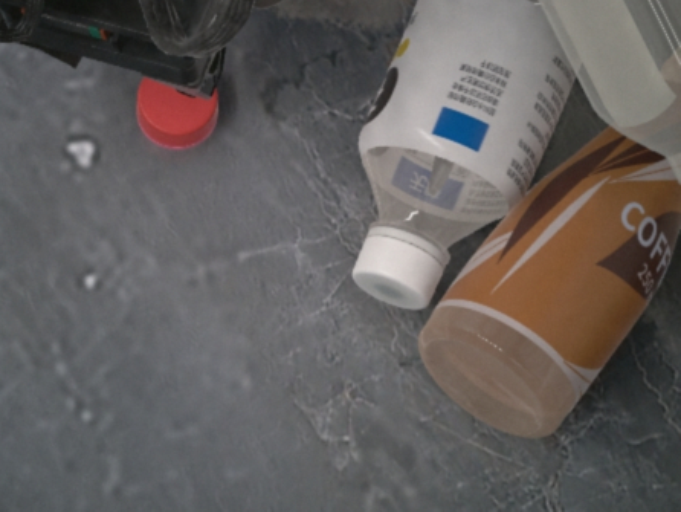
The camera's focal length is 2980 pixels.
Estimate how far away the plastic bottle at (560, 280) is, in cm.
104.7
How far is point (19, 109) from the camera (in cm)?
110.8
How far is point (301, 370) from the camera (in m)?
1.081
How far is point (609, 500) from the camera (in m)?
1.070
